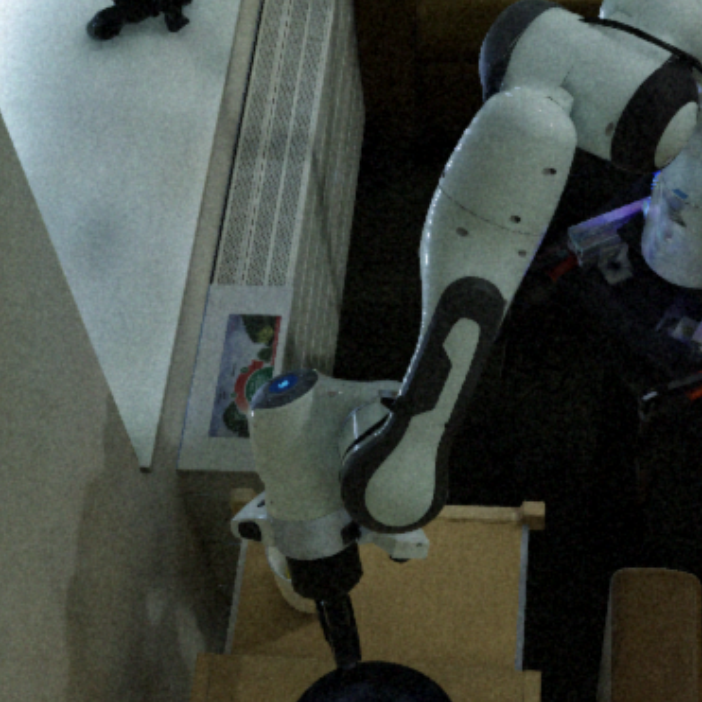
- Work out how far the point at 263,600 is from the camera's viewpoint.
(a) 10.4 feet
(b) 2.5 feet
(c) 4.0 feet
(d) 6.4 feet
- d
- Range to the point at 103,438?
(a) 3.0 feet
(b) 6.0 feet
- b
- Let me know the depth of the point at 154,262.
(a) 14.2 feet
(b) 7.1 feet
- b
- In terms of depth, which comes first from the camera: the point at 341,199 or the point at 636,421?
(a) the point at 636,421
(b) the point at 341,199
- a
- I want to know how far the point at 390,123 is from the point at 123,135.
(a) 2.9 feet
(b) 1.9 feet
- a
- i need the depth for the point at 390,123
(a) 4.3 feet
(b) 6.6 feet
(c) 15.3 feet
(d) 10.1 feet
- d
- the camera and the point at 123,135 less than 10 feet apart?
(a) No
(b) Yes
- b
